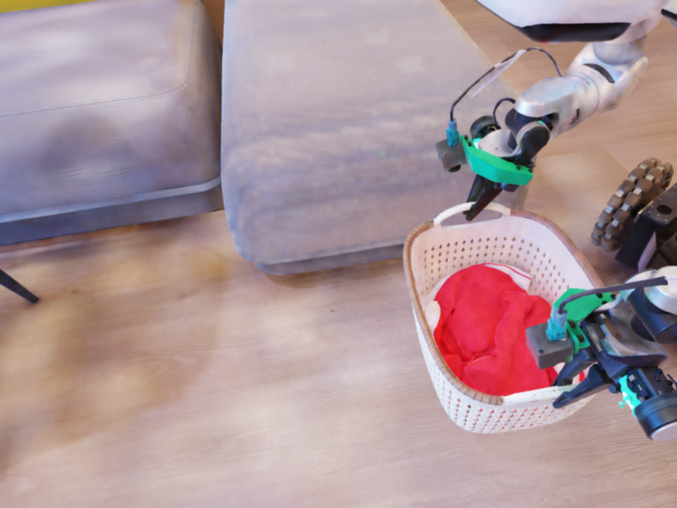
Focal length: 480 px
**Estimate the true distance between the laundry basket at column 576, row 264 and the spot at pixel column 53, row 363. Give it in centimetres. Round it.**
My estimate is 93cm.

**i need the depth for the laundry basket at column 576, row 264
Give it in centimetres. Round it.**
Depth: 64cm.

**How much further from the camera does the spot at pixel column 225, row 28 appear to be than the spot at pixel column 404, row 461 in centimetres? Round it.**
40cm.

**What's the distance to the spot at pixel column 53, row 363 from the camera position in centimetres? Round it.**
Depth: 92cm.

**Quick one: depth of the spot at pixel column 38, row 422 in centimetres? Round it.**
Close to 84cm.

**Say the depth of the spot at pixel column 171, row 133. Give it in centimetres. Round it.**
The depth is 99cm.

